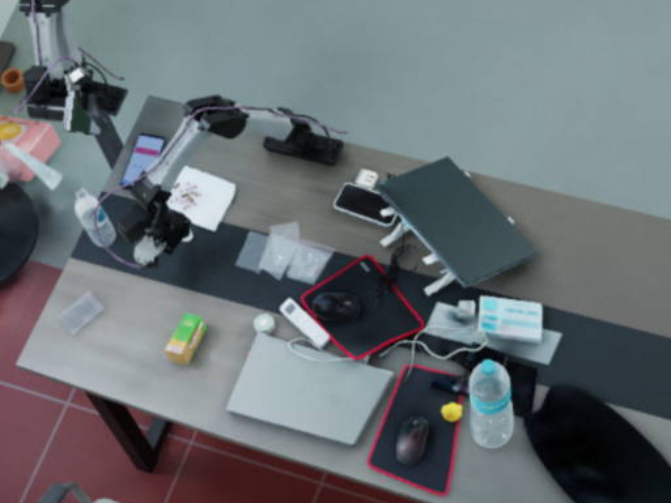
### I want to know how far the black red edged mouse mat @ (393, 319) is from the clear water bottle @ (496, 401). Report lengths in meters. Format: JSON
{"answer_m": 0.48}

### how far away is the zip bag @ (88, 303) from the silver laptop @ (294, 393)
Report lengths in meters. Format: JSON
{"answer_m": 0.59}

### Calculate the distance from the dark laptop @ (467, 224) to the spot at pixel (296, 484). Report lengths in meters. Format: JSON
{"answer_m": 1.05}

### I want to know how far the black red edged mouse mat @ (393, 319) is from the camera. Report lengths in meters. Format: JSON
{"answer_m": 4.08}

### Next, the distance between the spot at pixel (115, 299) and the spot at pixel (11, 103). Report lengths in meters. Format: JSON
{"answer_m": 1.51}

### Depth reading at the spot at pixel (444, 459) in meters? Format: JSON
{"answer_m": 3.89}

